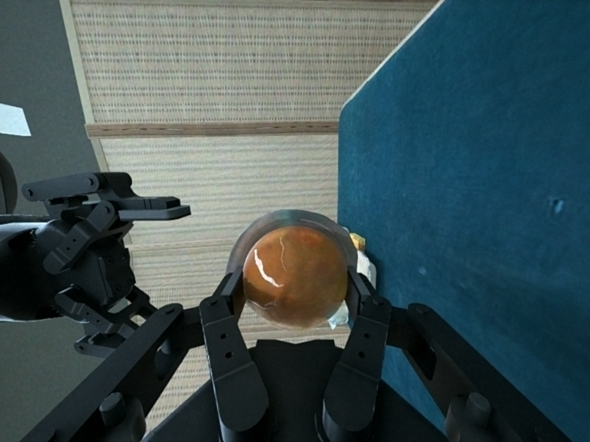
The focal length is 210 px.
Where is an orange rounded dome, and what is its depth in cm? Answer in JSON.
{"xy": [299, 292], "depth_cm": 11.5}
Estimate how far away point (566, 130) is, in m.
0.147
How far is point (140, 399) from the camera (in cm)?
7.3
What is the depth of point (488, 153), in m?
0.203
